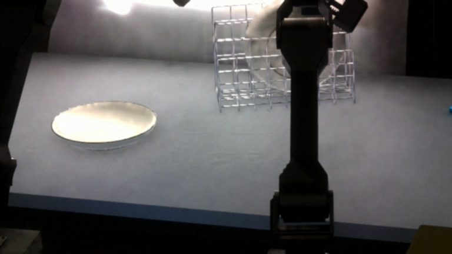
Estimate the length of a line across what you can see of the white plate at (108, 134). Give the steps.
Real span ≈ 17.5 cm
Opposite edges: (51, 126), (154, 126)
Span in pixels = 154 − 51 = 103 px
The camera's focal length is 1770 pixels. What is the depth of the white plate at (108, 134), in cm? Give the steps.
Depth = focal length × real span ÷ span in pixels = 1770 × 17.5 ÷ 103 = 300.7 cm
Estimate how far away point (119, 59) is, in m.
3.353
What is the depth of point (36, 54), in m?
3.401
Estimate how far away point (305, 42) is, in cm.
258.6
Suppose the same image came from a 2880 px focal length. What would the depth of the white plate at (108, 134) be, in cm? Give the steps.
Depth = focal length × real span ÷ span in pixels = 2880 × 17.5 ÷ 103 = 489.3 cm
